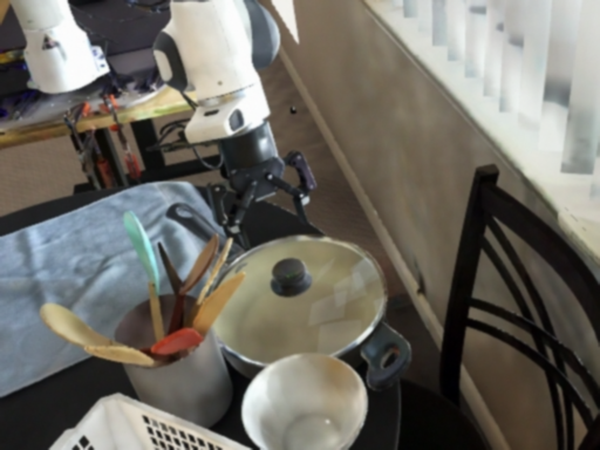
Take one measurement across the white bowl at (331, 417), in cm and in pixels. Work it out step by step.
True size ~ 15.7 cm
Opposite edges: (242, 401), (367, 401)
Size in pixels = 367 - 242 = 125 px
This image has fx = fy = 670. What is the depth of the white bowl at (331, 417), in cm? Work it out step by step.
Distance = focal length * true size / size in pixels = 670 * 15.7 / 125 = 84.2 cm
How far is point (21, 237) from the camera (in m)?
1.332
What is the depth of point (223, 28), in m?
0.839
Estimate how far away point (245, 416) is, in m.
0.835
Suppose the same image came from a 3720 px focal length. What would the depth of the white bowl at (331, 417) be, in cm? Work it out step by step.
Distance = focal length * true size / size in pixels = 3720 * 15.7 / 125 = 467.2 cm
